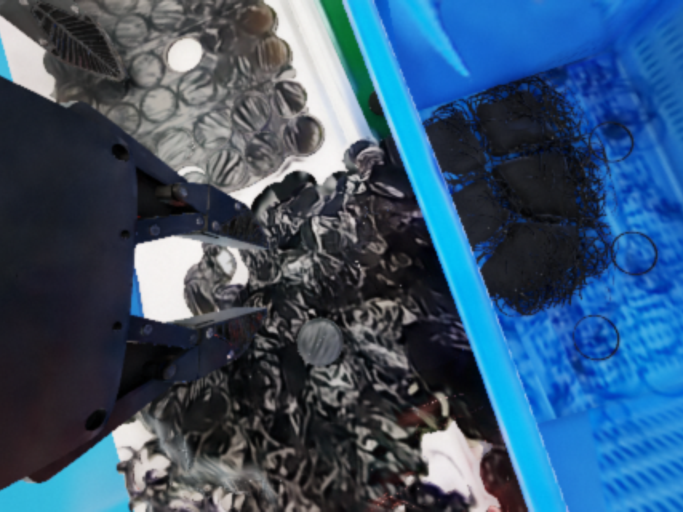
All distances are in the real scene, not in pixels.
point x=168, y=492 ↔ point x=272, y=248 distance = 23.1cm
point x=544, y=200 ↔ point x=375, y=202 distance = 14.8cm
closest between point x=359, y=471 and point x=168, y=492 = point x=359, y=471
